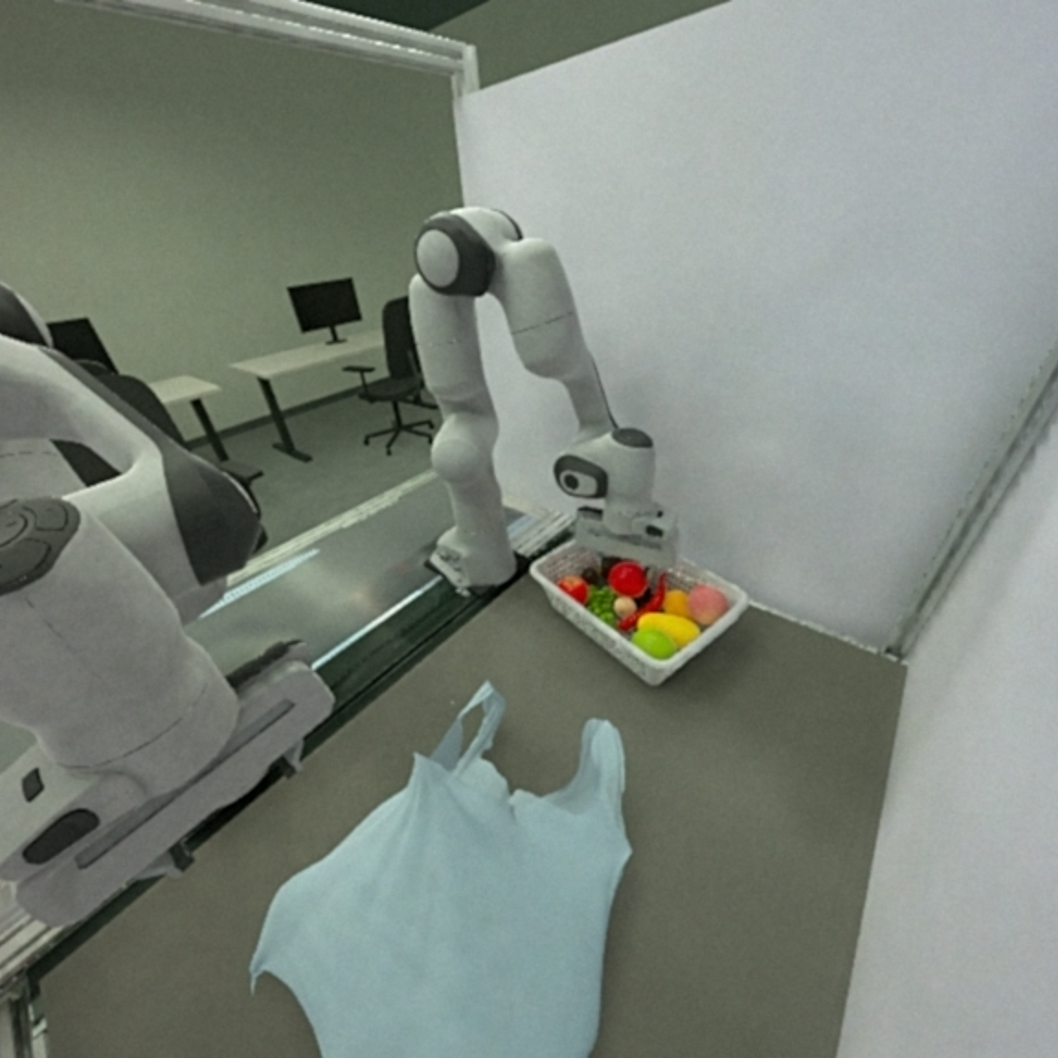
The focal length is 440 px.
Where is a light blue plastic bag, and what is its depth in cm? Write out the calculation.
Pixel: (395, 919)
Edge pixels: (328, 855), (609, 908)
Size in the image = √((609 - 328)² + (908 - 855)²) = 286 px
True size ≈ 34.0 cm
Depth = focal length × true size / size in the image = 440 × 34.0 / 286 = 52.3 cm
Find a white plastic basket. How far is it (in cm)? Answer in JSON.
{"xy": [654, 665], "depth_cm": 69.5}
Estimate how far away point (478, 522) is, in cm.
94.6
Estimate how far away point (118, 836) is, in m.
0.290
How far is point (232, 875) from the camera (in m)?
0.600
